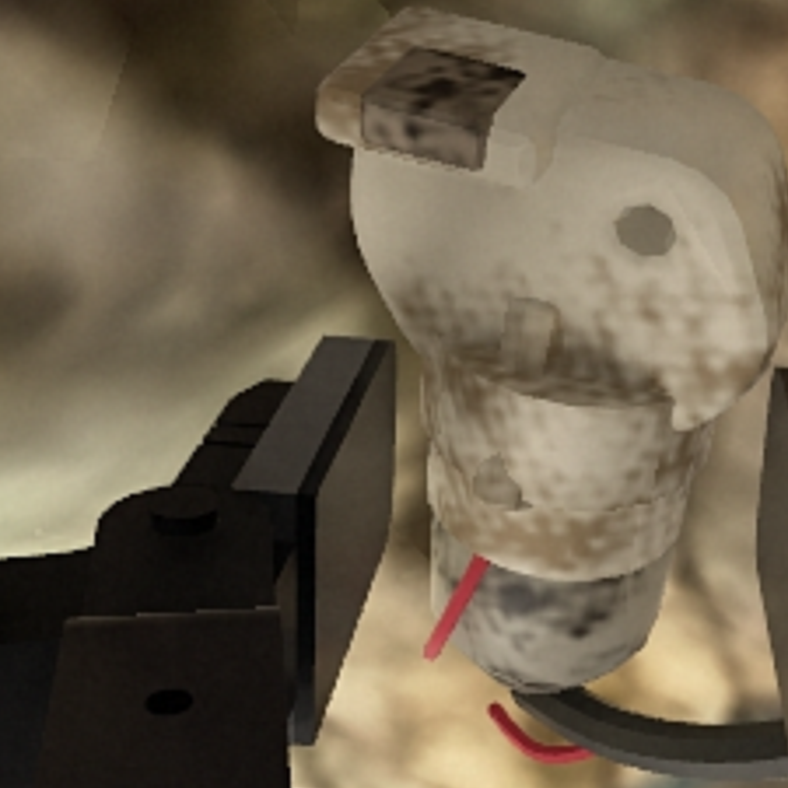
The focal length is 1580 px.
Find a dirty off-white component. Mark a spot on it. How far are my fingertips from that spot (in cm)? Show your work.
Where the fingertips would meet: pixel (577, 467), depth ≈ 15.2 cm
Dirty off-white component: pixel (516, 253), depth ≈ 15.1 cm
Ahead = object depth - fingertip depth = 15.1 - 15.2 = -0.1 cm
Right of the fingertips ≈ -0.6 cm
Down from the fingertips ≈ -2.1 cm
Straight-line distance = sqrt(ahead^2 + right^2 + down^2) = sqrt((-0.1)^2 + (-0.6)^2 + (-2.1)^2) = 2.2 cm
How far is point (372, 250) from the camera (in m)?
0.156
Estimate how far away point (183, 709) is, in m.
0.084
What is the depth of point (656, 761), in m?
0.167
